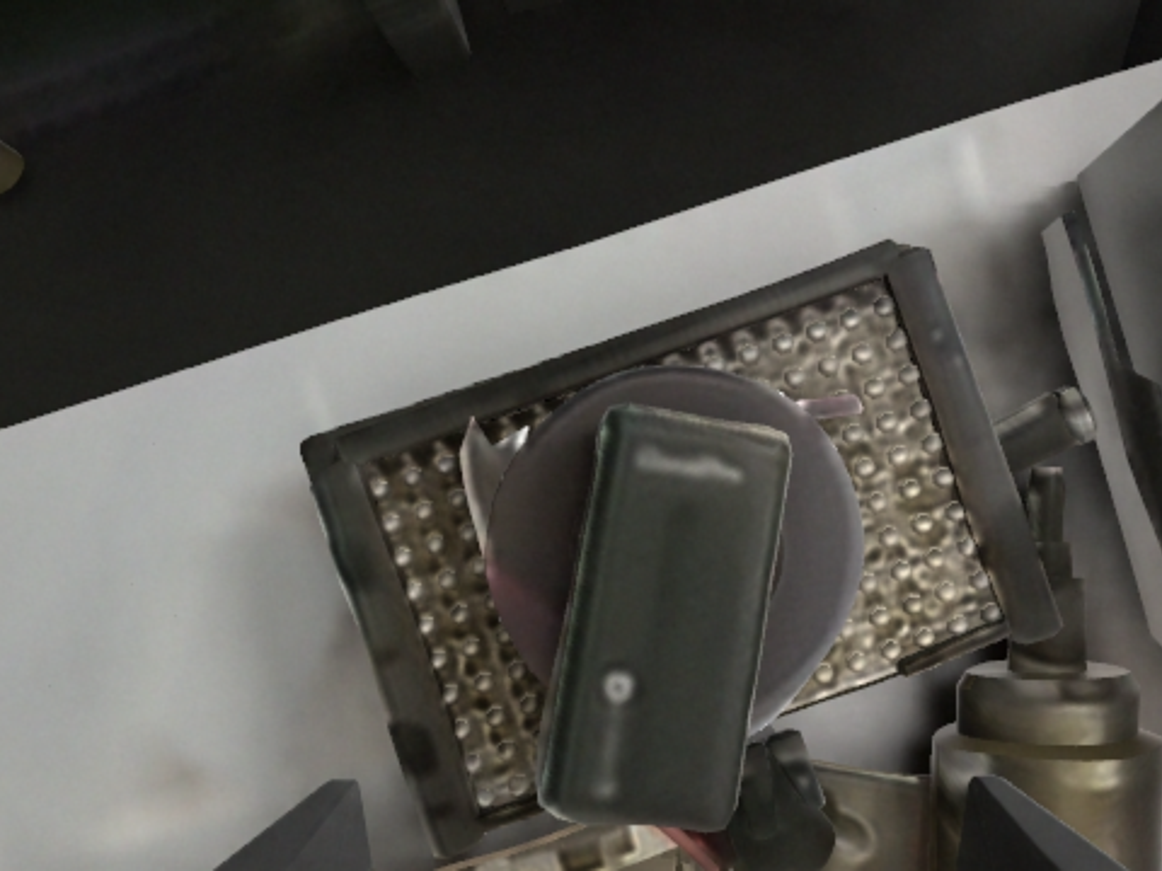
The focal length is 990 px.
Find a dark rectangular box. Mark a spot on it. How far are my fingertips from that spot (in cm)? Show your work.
Where the fingertips would meet: pixel (663, 823), depth ≈ 10.5 cm
Dark rectangular box: pixel (671, 562), depth ≈ 17.7 cm
Ahead = object depth - fingertip depth = 17.7 - 10.5 = 7.2 cm
Right of the fingertips ≈ 0.3 cm
Down from the fingertips ≈ -1.8 cm
Straight-line distance = √(ahead² + right² + down²) = √(7.2² + 0.3² + (-1.8)²) = 7.4 cm
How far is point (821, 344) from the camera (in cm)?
21.8
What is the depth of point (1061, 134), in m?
0.28
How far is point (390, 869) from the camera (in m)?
0.28
